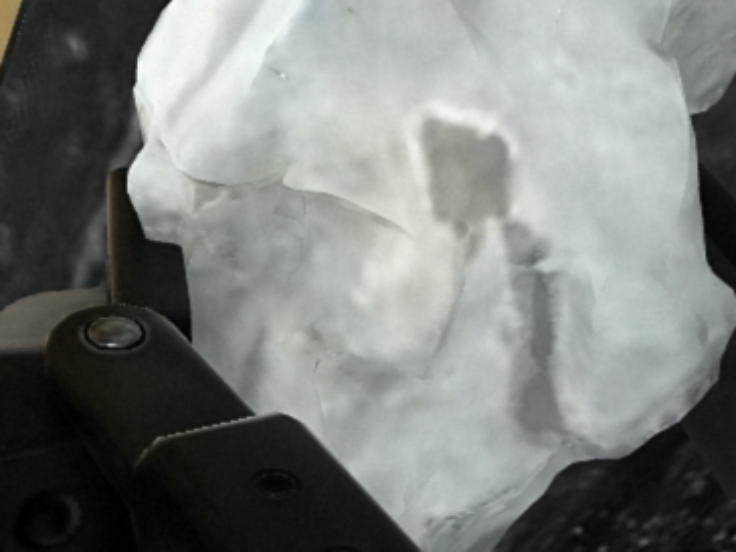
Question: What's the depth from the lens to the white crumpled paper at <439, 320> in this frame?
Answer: 13.2 centimetres

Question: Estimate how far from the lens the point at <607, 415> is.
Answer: 14.8 centimetres

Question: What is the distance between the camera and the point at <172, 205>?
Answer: 13.4 centimetres

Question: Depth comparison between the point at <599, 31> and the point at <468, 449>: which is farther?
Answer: The point at <468, 449>

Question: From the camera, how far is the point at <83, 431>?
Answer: 11.2 centimetres

